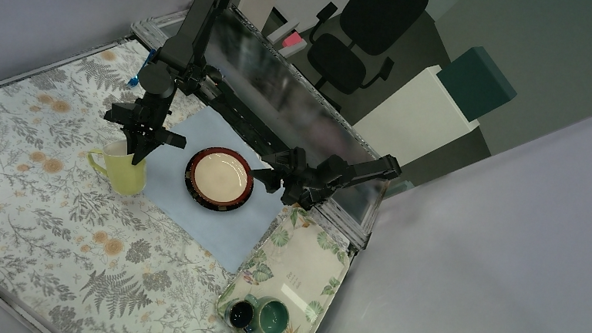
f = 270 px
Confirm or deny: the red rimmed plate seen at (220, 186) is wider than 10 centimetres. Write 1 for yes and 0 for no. 1
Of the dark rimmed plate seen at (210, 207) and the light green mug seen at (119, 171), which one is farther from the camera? the dark rimmed plate
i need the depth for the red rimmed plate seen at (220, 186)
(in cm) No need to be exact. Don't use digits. eighty-eight centimetres
